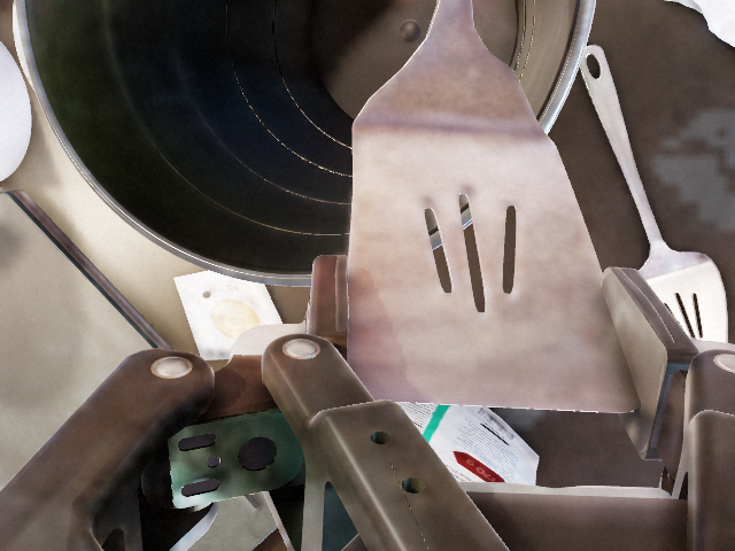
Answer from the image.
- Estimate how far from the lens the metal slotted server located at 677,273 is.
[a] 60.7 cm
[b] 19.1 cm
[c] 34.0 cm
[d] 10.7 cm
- a
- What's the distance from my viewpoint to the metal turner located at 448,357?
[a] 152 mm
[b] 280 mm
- a
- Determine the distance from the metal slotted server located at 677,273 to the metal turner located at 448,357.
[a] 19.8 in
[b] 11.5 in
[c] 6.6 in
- a
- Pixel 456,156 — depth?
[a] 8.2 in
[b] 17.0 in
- a
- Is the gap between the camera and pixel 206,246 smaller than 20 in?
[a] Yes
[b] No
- a
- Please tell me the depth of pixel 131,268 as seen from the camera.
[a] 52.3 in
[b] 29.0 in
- b
